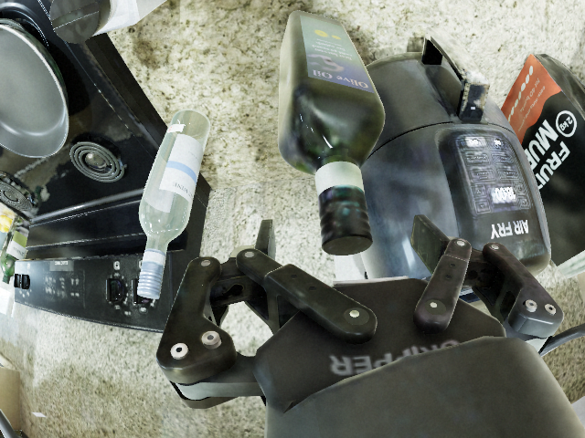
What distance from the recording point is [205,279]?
0.097 metres

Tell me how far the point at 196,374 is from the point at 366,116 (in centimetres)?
17.7

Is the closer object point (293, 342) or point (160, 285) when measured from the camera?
point (293, 342)

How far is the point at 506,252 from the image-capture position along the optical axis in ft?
0.320

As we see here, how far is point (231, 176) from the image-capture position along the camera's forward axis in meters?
0.574

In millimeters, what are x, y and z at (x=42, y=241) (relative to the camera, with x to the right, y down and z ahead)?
(-796, 71, 579)

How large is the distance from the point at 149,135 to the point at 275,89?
0.221 m

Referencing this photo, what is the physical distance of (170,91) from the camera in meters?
0.370

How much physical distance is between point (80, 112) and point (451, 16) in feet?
1.940

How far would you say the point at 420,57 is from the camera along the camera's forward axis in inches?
11.28

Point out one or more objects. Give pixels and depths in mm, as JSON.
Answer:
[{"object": "dark green bottle", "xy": [319, 91], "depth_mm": 167}, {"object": "clear bottle", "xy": [175, 175], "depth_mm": 332}]

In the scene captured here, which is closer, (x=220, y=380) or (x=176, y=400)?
(x=220, y=380)

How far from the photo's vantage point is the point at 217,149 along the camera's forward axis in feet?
1.631

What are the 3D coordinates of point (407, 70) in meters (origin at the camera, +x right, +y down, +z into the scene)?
(0.146, -0.189, 0.280)

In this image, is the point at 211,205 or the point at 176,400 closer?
the point at 176,400

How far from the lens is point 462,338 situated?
62mm

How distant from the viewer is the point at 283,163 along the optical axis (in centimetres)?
54.3

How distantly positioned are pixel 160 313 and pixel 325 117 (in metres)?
0.417
